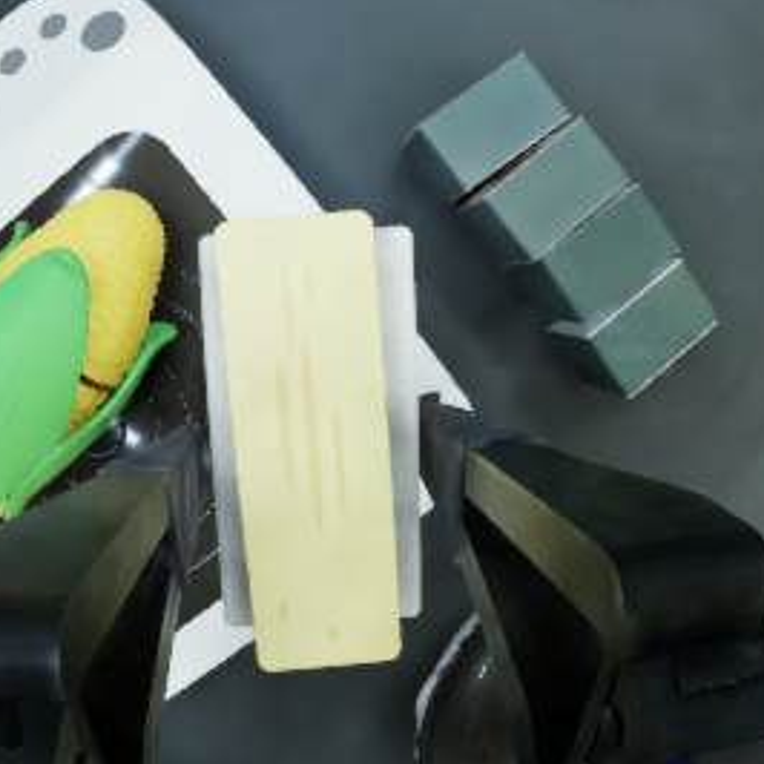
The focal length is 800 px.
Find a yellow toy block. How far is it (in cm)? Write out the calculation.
Pixel: (297, 598)
Opposite edges: (292, 215), (329, 665)
Apparent span = sqrt((329 - 292)**2 + (665 - 215)**2) = 452 px
Physical span ~ 7.5 cm
Distance from the camera = focal length * physical span / apparent span = 800 * 7.5 / 452 = 13.3 cm
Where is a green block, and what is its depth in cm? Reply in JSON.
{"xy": [621, 248], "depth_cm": 19.0}
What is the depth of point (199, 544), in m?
0.21
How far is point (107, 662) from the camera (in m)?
0.11
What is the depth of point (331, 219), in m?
0.12
